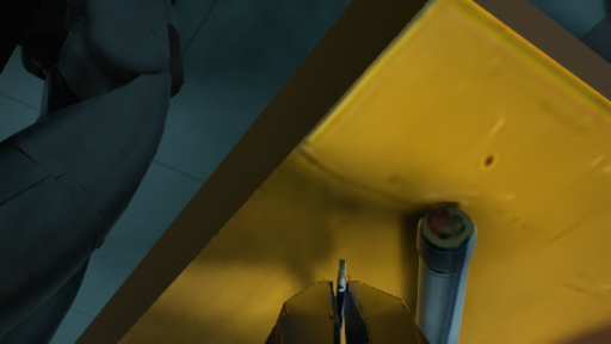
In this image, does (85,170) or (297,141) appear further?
(85,170)

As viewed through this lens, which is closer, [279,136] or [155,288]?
[279,136]

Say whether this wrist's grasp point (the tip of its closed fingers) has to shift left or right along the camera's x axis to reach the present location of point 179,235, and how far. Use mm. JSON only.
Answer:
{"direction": "left", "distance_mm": 38}

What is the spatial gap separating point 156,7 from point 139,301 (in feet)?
1.648

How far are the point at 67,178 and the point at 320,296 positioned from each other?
35.7 cm

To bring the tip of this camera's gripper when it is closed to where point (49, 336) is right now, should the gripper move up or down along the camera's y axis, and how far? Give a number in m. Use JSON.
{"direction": "down", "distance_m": 0.143}

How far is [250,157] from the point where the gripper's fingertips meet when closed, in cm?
3.3

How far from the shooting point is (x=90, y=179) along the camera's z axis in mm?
431

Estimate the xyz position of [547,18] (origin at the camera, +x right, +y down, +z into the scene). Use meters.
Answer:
(0.046, -0.029, 0.114)

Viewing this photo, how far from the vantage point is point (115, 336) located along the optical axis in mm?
160

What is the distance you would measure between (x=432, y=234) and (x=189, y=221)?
0.203 ft

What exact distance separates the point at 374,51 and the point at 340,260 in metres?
0.038

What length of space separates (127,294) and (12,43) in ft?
1.156

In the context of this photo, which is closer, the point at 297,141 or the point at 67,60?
the point at 297,141

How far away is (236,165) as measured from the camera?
132 millimetres

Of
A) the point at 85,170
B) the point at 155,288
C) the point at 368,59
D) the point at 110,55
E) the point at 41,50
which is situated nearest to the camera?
the point at 368,59

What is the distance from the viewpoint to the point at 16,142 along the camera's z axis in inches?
16.33

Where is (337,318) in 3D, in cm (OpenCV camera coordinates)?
(0.5, 2.3, 9.3)

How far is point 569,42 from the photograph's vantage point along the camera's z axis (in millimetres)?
113

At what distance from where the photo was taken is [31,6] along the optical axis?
0.426 metres

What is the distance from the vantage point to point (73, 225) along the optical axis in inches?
15.71

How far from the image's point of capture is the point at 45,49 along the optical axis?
0.917 metres

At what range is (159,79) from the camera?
550 millimetres

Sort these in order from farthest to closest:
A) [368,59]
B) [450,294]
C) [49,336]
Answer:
[49,336]
[450,294]
[368,59]

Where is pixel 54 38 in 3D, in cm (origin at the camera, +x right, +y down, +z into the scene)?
(-39.4, -20.9, 93.6)

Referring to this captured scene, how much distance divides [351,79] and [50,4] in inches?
36.12

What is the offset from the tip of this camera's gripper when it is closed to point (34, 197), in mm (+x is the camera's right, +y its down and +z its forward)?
(-184, -7, 269)
